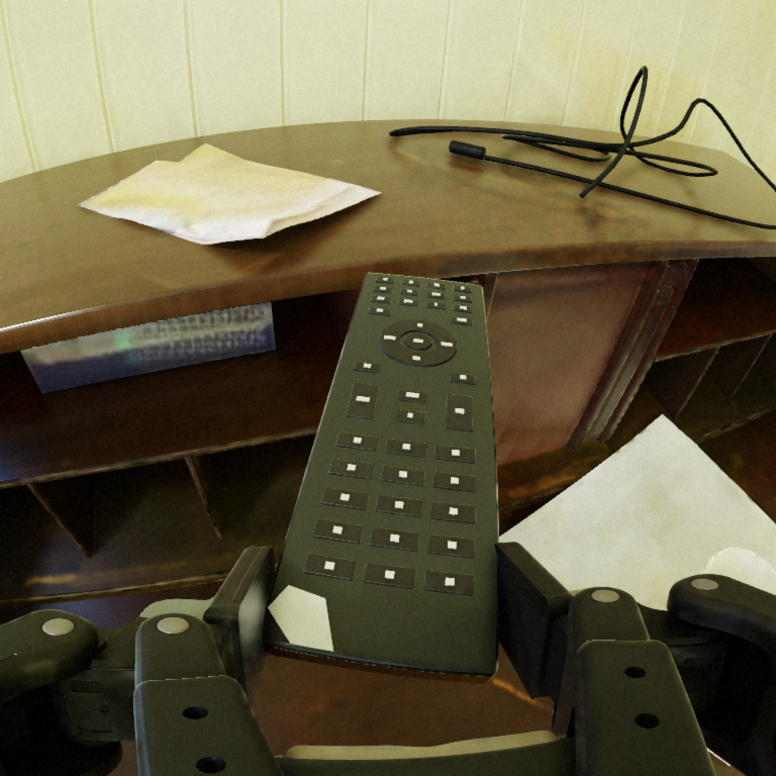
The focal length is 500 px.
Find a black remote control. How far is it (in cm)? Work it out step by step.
Location: (379, 492)
Opposite edges: (307, 465), (497, 486)
Apparent size = sqrt((497 - 307)**2 + (486 - 465)**2) = 191 px
Real size ~ 5.0 cm
Depth = focal length * real size / apparent size = 500 * 5.0 / 191 = 13.1 cm
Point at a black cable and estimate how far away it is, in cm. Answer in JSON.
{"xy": [461, 150], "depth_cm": 34.7}
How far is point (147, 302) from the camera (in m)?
0.217
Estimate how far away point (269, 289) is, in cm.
23.2
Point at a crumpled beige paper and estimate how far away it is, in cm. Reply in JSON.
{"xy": [254, 203], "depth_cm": 26.9}
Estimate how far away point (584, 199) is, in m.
0.312
